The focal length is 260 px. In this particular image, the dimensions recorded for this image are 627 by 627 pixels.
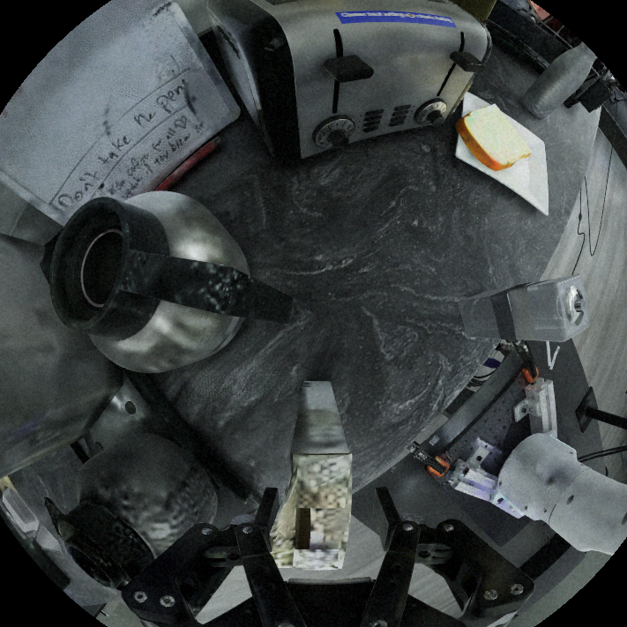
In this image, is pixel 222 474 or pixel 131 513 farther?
pixel 222 474

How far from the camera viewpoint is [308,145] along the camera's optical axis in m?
0.252

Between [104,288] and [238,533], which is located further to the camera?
[104,288]

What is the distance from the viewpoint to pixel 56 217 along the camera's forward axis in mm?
199

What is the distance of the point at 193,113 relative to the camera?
0.803 ft

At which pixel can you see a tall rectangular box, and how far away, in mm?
(315, 519), 109 mm

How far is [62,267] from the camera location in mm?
128

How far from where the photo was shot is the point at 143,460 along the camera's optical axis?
198 mm

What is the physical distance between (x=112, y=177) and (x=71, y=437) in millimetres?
349

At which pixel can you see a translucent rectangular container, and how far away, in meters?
(566, 318), 0.125 meters

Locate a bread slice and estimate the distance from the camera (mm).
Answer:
[489,150], 254 mm

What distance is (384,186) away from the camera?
285 mm

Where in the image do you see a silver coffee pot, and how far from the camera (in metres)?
(158, 311), 0.156 metres

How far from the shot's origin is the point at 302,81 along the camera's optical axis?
0.512 ft

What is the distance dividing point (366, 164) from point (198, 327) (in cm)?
27.1

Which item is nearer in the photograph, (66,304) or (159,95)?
(66,304)

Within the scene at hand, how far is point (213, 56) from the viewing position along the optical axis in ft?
0.802

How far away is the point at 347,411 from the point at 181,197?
26.7 cm

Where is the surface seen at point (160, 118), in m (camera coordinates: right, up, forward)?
(-0.193, 0.242, 0.220)

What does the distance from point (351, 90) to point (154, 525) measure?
444 millimetres

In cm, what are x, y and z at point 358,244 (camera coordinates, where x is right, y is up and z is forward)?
(5.0, 7.7, 28.2)
